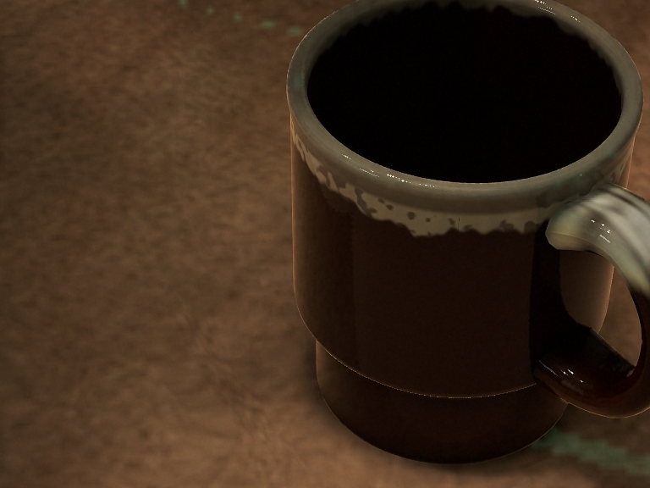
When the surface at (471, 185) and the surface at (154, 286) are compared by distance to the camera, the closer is the surface at (471, 185).
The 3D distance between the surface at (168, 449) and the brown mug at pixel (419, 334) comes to 3 inches.
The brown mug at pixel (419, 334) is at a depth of 19 inches.
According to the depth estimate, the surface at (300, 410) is 21 inches from the camera.
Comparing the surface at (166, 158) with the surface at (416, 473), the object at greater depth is the surface at (166, 158).
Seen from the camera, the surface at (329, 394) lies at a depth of 21 inches.
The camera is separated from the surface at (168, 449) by 21 inches.
